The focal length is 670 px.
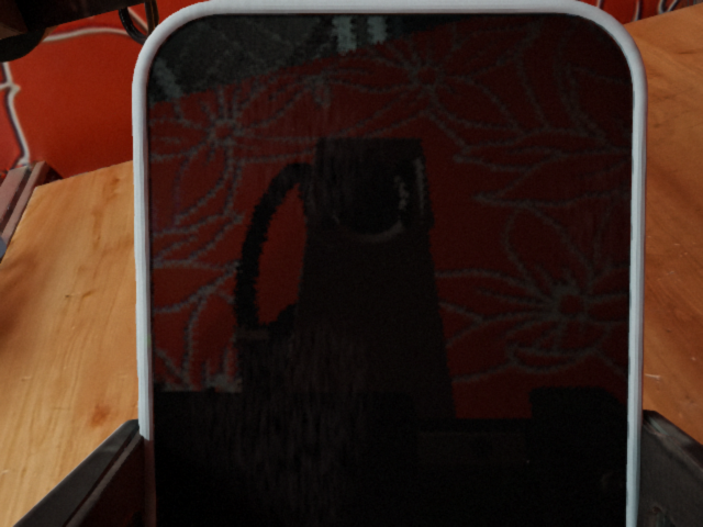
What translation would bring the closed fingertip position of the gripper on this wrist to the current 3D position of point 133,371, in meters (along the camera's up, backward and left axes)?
(-0.037, -0.315, 0.142)

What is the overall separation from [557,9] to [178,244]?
0.210 feet

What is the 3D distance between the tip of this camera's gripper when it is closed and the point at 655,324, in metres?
0.299

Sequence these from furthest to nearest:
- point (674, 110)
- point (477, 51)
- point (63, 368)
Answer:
point (674, 110) → point (63, 368) → point (477, 51)

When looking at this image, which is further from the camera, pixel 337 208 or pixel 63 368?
pixel 63 368

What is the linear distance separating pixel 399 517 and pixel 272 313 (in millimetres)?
36

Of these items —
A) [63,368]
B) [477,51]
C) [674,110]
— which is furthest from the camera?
[674,110]

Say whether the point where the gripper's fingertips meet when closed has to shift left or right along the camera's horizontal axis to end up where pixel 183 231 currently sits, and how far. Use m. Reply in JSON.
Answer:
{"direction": "left", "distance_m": 0.031}

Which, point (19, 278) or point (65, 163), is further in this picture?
point (65, 163)

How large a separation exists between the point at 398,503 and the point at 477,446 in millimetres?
15

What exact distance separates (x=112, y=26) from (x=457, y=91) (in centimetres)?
64.6

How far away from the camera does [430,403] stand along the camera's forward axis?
0.100 meters

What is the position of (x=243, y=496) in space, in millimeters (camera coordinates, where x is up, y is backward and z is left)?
(-35, -100, 16)

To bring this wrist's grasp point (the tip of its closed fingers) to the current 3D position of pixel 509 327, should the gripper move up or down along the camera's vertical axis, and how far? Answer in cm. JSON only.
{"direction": "up", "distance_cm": 2.1}

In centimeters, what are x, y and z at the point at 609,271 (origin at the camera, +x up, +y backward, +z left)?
(-0.1, -9.9, -3.8)

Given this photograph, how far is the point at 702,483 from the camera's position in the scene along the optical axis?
8.4 cm

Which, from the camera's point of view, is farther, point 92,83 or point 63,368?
point 92,83

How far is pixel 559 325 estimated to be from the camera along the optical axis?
0.099m

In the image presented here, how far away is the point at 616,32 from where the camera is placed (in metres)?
0.096

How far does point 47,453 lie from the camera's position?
0.381 m

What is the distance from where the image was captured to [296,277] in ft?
0.323

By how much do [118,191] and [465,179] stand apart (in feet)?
1.900

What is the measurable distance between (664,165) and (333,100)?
440 mm

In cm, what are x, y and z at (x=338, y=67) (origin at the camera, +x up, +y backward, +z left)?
(2.8, -9.7, 0.2)

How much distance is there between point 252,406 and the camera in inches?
3.92

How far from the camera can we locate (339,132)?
9.8 centimetres

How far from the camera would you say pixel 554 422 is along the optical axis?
100 millimetres
